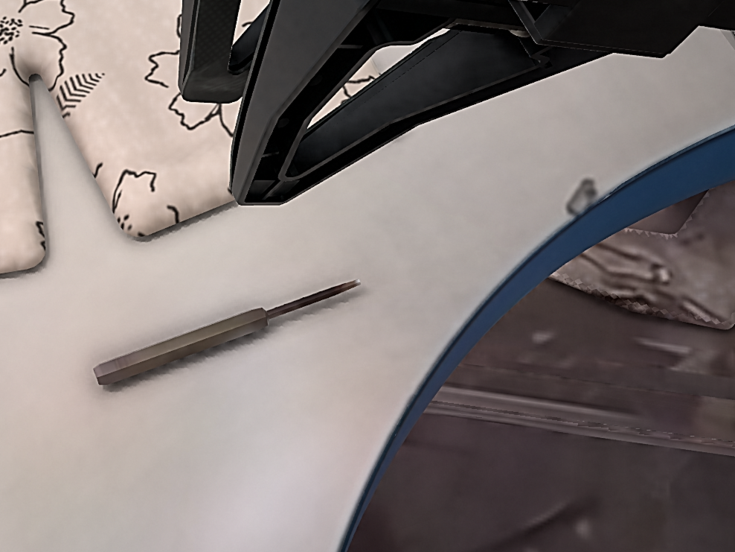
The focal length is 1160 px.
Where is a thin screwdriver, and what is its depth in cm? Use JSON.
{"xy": [137, 366], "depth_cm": 31.4}
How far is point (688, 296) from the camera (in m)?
1.15
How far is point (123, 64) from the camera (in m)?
0.36
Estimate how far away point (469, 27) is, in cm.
21.1
